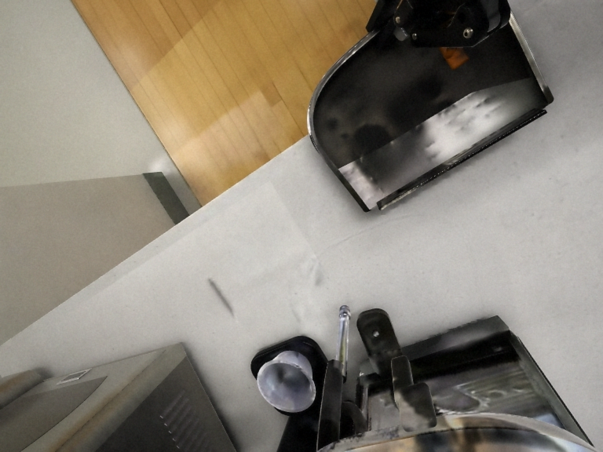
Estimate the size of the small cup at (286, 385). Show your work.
Real span: about 7.2 cm
Endpoints: (280, 353), (291, 411)
Apparent span = sqrt((291 - 280)^2 + (411 - 353)^2) = 59 px
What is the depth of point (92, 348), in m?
0.517
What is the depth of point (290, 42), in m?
1.100
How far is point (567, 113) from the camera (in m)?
0.269
